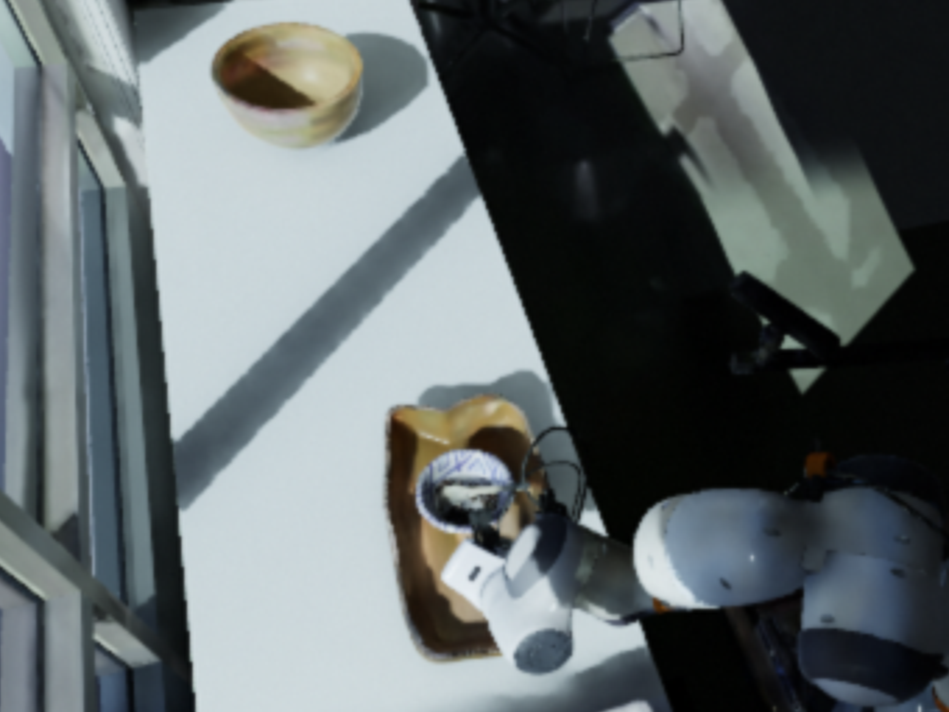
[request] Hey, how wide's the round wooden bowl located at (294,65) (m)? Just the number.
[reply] 0.28
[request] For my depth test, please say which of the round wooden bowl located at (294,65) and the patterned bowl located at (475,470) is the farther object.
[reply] round wooden bowl
